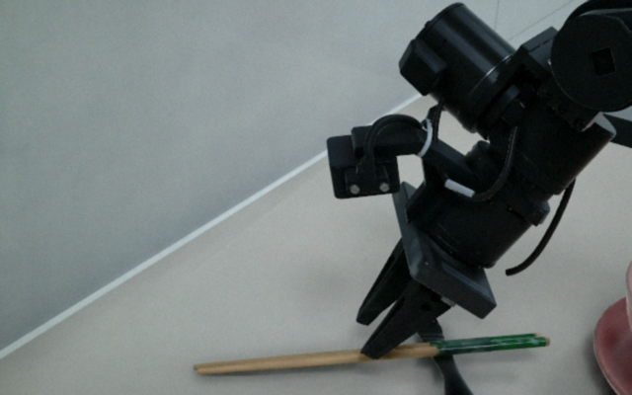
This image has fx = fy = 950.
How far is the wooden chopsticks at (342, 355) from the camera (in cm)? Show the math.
Actual span ~ 23.9 cm
Opposite edges: (193, 368), (549, 339)
Apparent span = sqrt((549 - 193)**2 + (368 - 339)**2) = 357 px
Distance = focal length * actual span / apparent span = 950 * 23.9 / 357 = 63.6 cm
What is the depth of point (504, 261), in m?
0.768
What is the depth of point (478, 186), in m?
0.563
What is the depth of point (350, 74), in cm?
92.2
